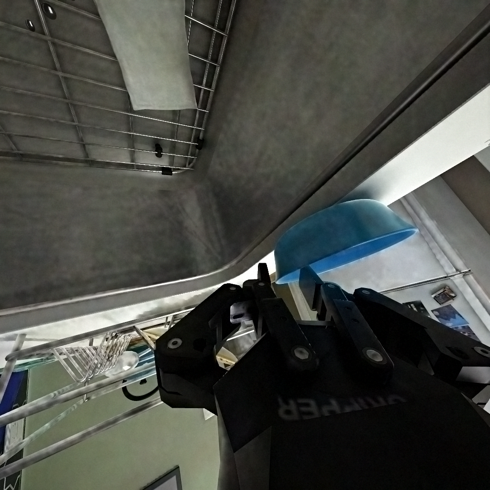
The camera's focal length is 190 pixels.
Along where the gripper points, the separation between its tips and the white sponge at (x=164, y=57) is 8.2 cm.
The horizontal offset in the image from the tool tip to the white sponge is 11.5 cm left.
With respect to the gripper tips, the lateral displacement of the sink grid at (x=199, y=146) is 11.1 cm left.
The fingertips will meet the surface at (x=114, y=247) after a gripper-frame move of 22.9 cm left, 1.2 cm down and 11.3 cm forward.
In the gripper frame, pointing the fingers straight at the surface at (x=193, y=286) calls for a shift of 12.0 cm left and 8.3 cm down.
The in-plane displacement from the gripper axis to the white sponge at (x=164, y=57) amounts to 11.5 cm left and 19.8 cm up.
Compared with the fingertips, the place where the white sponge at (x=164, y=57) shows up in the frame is higher.
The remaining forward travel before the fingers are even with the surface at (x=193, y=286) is 12.4 cm.
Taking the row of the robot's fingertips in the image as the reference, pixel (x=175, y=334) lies below it.
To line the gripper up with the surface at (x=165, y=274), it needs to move 16.0 cm left.
